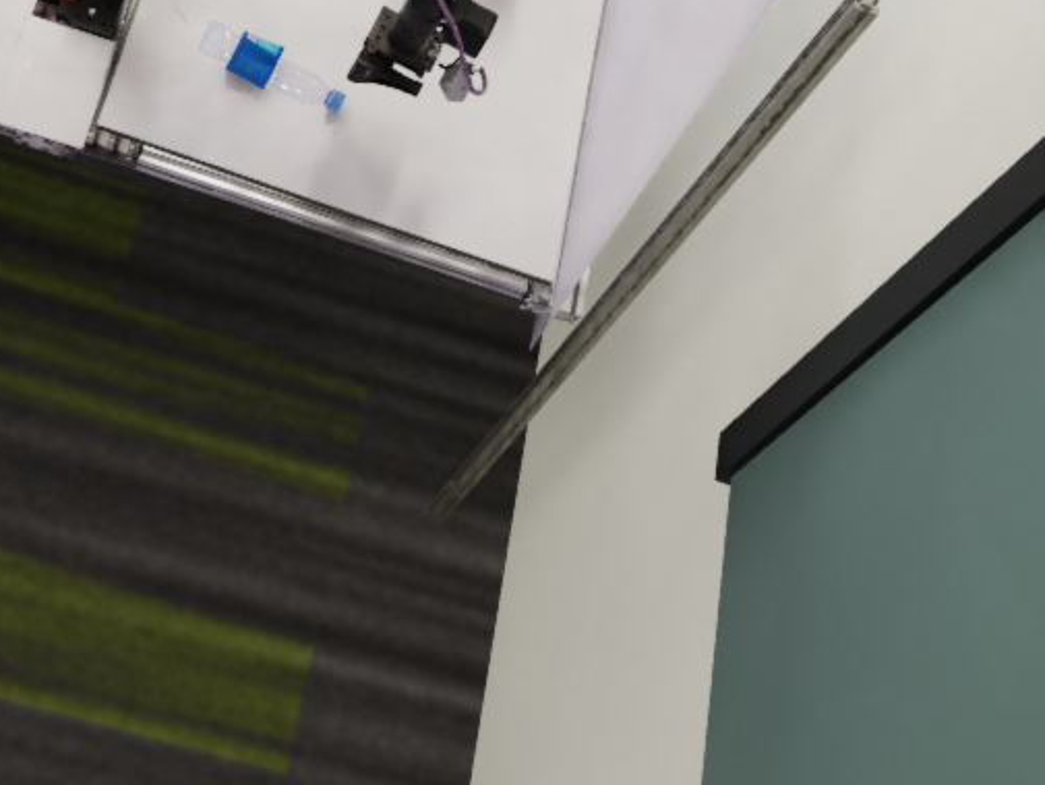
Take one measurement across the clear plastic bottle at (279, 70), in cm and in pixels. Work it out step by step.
Real span ≈ 21.6 cm
Endpoints: (202, 38), (337, 94)
Apparent span = √((337 − 202)² + (94 − 38)²) = 146 px
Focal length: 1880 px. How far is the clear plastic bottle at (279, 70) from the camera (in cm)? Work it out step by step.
Distance from the camera = focal length × real span / apparent span = 1880 × 21.6 / 146 = 278.1 cm
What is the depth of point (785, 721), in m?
1.999
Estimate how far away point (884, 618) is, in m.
1.847
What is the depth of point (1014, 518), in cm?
166.1
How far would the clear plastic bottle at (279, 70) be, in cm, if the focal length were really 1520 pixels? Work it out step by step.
Distance from the camera = focal length × real span / apparent span = 1520 × 21.6 / 146 = 224.9 cm
